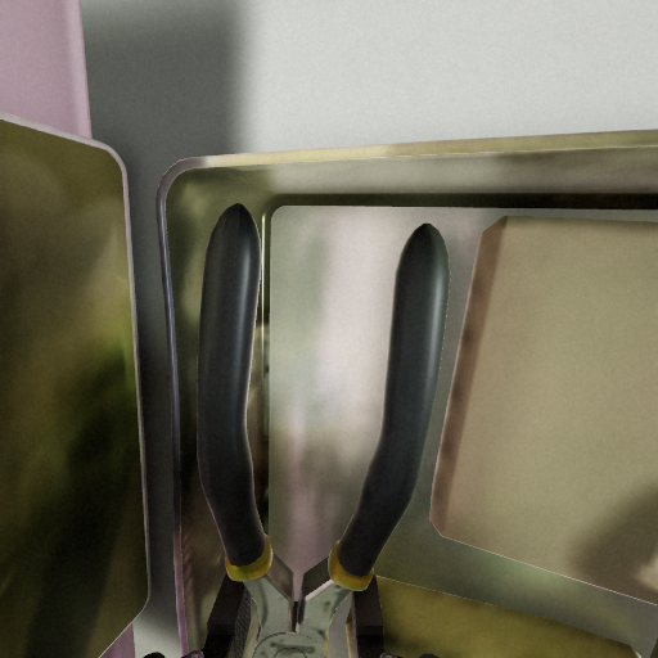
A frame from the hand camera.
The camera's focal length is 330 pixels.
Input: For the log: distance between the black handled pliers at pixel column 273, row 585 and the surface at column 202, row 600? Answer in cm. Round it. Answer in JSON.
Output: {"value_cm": 3}
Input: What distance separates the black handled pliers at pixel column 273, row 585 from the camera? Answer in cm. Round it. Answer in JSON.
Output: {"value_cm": 10}
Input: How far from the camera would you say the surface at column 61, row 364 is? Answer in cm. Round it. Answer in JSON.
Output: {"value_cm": 12}
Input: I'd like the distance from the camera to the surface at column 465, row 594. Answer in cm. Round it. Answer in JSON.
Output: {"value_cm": 12}
